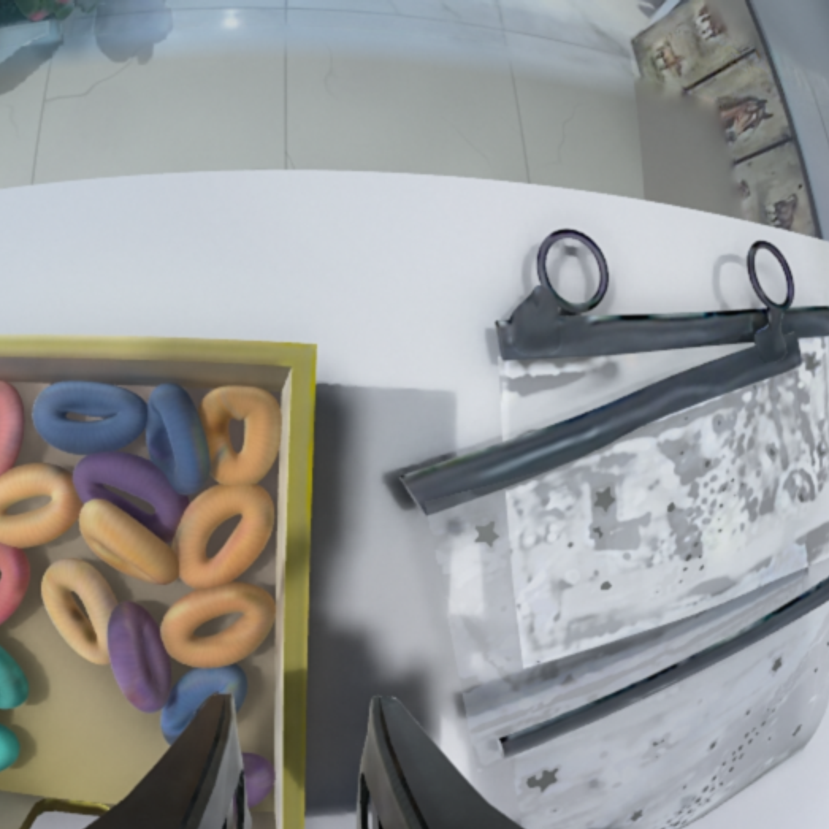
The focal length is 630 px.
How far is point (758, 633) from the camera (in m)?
0.143
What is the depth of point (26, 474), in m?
0.129
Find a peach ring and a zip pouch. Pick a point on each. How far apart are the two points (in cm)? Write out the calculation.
Peach ring: pixel (254, 531), depth: about 13.6 cm
Zip pouch: pixel (628, 538), depth: about 14.8 cm
Difference in the image plane: about 9.2 cm
Depth difference = 14.8 - 13.6 = 1.2 cm
Total distance = sqrt(difference in the image plane^2 + depth difference^2) = sqrt(9.2^2 + 1.2^2) = 9.3 cm
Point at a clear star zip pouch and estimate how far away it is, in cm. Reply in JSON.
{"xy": [611, 761], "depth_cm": 13.7}
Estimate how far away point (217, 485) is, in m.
0.138
